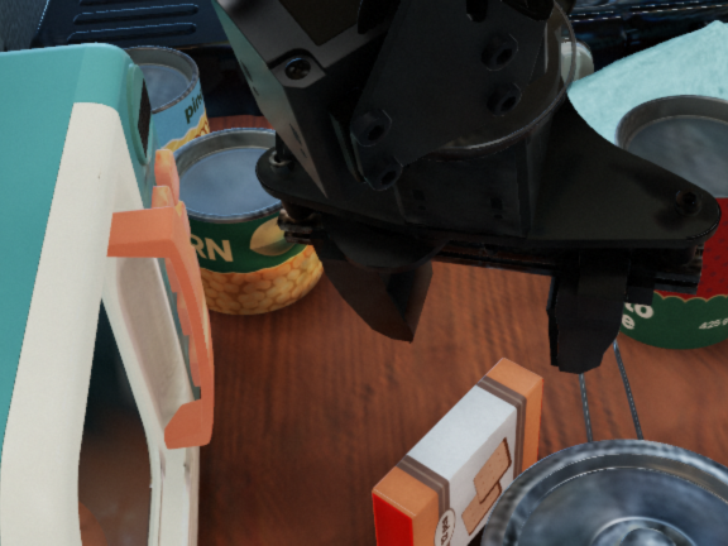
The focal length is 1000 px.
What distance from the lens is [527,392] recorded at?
335 mm

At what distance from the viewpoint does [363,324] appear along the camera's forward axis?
0.434 metres

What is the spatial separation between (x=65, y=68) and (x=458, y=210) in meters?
0.160

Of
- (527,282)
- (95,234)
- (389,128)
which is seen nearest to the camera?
(389,128)

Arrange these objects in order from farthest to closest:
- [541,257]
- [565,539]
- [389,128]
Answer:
[565,539] → [541,257] → [389,128]

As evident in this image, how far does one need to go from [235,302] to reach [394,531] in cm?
15.7

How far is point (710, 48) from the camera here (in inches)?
20.74

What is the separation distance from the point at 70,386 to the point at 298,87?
0.103 metres

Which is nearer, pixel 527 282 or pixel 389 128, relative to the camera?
pixel 389 128

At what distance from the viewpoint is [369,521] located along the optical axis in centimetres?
35.8

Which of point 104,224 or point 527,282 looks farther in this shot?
point 527,282

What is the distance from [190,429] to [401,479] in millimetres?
83

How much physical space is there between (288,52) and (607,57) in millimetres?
446

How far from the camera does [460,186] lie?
19.9 cm

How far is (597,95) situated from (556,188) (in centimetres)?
33.9

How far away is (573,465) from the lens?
1.093ft

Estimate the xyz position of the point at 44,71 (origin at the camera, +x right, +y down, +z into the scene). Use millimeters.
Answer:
(-99, -62, 310)

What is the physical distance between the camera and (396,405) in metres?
0.398

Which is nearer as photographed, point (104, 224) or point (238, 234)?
point (104, 224)

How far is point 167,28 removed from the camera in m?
0.559

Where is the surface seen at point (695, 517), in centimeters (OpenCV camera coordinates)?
(10.6, 7.8, 31.6)

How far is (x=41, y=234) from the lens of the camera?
0.248 metres

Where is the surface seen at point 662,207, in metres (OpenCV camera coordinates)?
(0.063, -0.014, 0.209)
